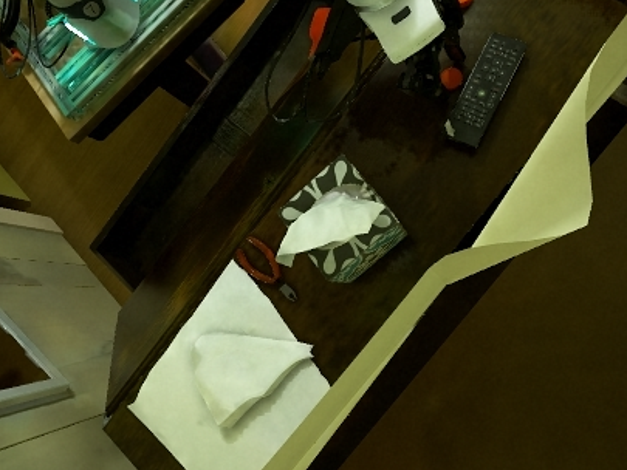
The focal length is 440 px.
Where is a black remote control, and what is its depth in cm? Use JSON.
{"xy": [471, 104], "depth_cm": 62.5}
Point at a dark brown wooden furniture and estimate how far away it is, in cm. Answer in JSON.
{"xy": [268, 175], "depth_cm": 77.0}
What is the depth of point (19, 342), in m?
1.349
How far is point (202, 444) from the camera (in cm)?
70.5
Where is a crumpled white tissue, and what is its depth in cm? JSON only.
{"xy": [219, 356], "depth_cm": 68.8}
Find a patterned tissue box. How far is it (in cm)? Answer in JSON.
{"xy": [344, 235], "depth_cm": 42.0}
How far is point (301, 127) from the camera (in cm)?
77.6
